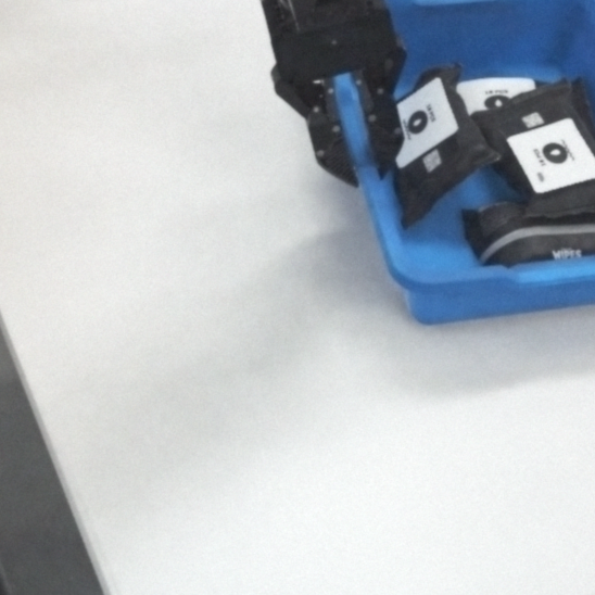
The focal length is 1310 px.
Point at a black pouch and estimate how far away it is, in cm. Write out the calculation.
Location: (547, 171)
Edge pixels: (505, 184), (591, 137)
Size in the image = sqrt((591 - 505)^2 + (184 - 137)^2) = 98 px
Actual size: about 7.6 cm
Distance = focal length * actual size / size in the image = 1310 * 7.6 / 98 = 101.6 cm
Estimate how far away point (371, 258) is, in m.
0.977
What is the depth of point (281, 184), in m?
1.022
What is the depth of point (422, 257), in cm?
97.7
